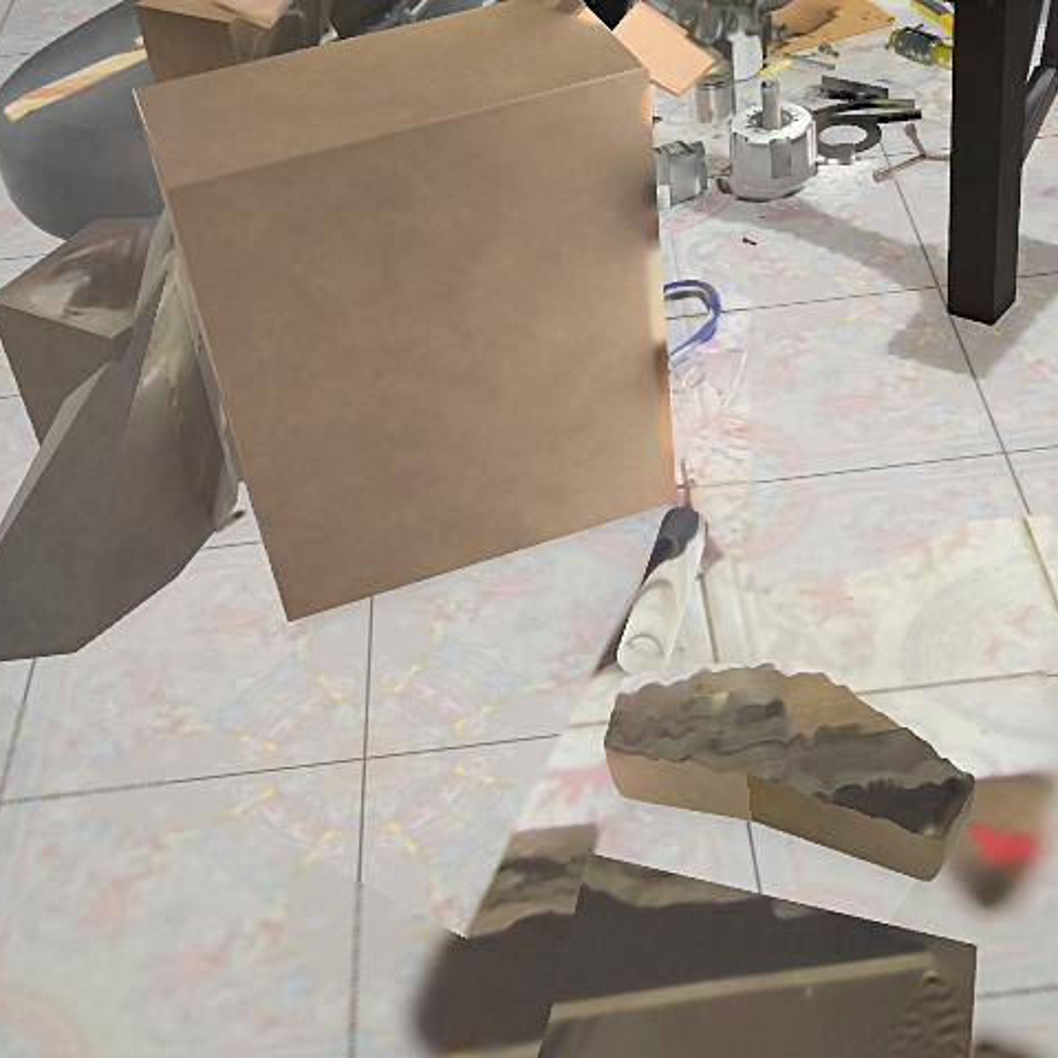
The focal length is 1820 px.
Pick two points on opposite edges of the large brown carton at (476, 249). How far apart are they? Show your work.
Actual size ≈ 46.0 cm
Edge pixels: (412, 24), (560, 537)
Size in the image = √((560 − 412)² + (537 − 24)²) = 534 px
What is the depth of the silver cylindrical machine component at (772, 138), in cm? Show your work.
Actual size ≈ 12.5 cm
Edge pixels: (768, 79), (776, 191)
Size in the image = √((776 − 768)² + (191 − 79)²) = 112 px
Depth = focal length × actual size ÷ size in the image = 1820 × 12.5 ÷ 112 = 203.1 cm
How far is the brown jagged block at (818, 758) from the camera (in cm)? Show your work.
Actual size ≈ 28.2 cm
Edge pixels: (615, 702), (973, 802)
Size in the image = √((973 − 615)² + (802 − 702)²) = 372 px
Depth = focal length × actual size ÷ size in the image = 1820 × 28.2 ÷ 372 = 138.0 cm
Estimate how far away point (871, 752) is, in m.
1.34
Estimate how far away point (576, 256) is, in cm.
147.0
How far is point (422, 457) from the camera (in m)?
1.53
